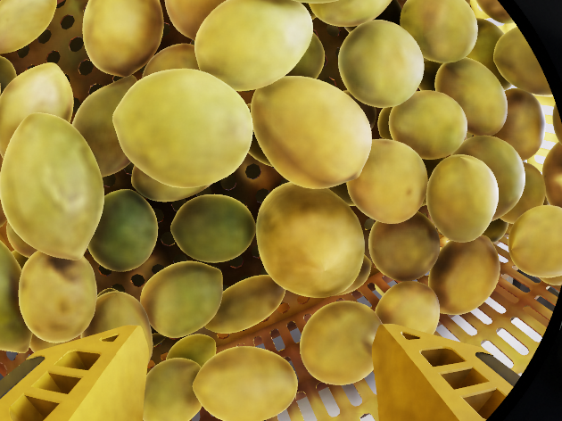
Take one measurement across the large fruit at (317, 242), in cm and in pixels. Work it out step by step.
Real size ≈ 6.6 cm
Edge pixels: (256, 232), (364, 250)
Apparent size = √((364 - 256)² + (250 - 232)²) = 109 px
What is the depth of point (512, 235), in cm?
15.3
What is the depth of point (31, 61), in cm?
15.9
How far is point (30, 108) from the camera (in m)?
0.132
